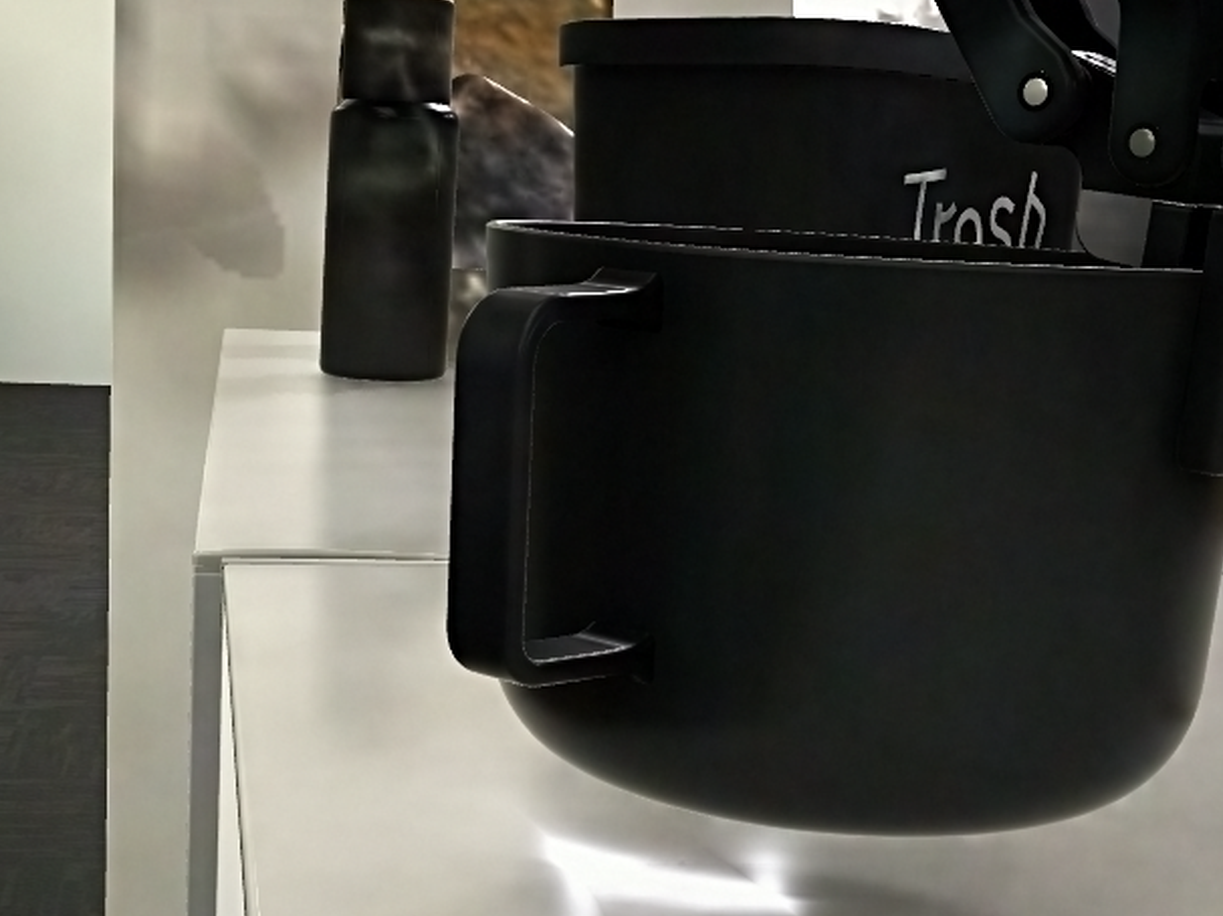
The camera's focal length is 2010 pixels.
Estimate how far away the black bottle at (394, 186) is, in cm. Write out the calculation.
Real span ≈ 7.5 cm
Edge pixels: (327, 183), (455, 189)
Span in pixels = √((455 - 327)² + (189 - 183)²) = 128 px
Depth = focal length · real span / span in pixels = 2010 · 7.5 / 128 = 117.8 cm
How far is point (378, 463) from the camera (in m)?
0.847
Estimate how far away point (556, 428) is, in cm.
29.9
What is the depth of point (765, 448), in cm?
27.8
